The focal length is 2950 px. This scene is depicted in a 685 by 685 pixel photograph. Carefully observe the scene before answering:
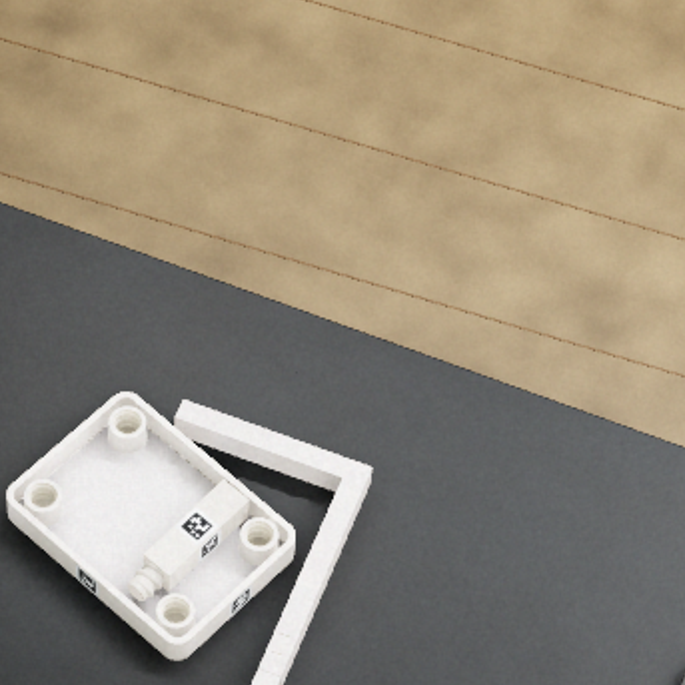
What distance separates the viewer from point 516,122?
12.099 ft

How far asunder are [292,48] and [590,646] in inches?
55.66

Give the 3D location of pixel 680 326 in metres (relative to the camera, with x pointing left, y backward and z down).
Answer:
(-0.405, -3.542, -0.019)

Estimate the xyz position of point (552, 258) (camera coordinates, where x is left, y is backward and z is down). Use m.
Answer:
(-0.254, -3.583, -0.101)

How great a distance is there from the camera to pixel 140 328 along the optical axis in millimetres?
2630

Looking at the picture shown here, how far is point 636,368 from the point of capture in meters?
3.507

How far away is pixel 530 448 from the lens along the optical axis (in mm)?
2588

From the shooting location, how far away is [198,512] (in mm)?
2492

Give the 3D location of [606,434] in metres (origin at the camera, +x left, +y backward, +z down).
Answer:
(-0.232, -2.600, 0.081)

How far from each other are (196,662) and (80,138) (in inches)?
51.15

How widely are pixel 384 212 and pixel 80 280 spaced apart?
999 mm

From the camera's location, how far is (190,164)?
3.625 m

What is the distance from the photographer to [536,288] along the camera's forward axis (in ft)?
11.677

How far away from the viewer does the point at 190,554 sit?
8.107ft

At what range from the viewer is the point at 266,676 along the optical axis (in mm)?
2423
